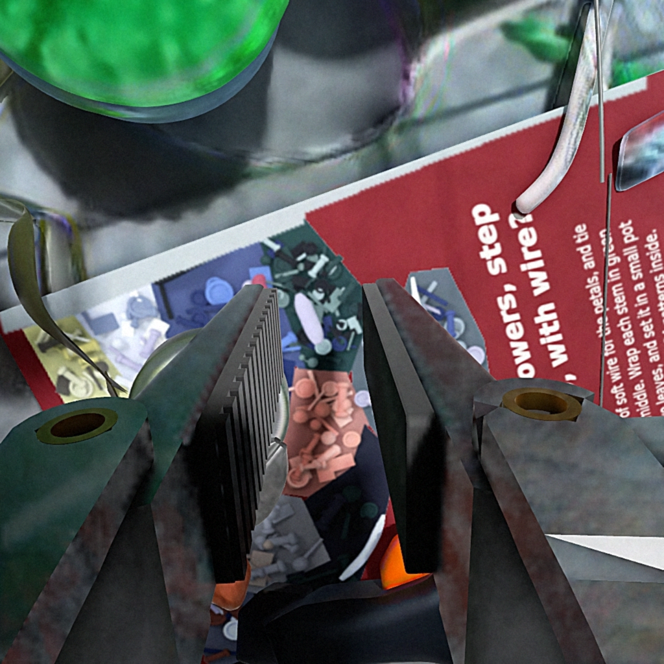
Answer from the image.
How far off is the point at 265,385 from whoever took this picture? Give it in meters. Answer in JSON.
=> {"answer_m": 0.084}
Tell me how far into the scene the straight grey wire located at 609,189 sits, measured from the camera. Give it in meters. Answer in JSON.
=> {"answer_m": 0.169}
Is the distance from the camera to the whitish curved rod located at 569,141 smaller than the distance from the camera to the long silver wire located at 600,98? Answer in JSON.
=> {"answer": false}
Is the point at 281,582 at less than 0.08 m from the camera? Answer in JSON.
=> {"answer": false}
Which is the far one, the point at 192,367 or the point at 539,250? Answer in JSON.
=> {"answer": "point at 539,250"}
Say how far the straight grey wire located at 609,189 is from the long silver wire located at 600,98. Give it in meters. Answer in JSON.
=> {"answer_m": 0.083}
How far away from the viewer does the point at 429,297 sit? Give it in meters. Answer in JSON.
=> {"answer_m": 0.173}
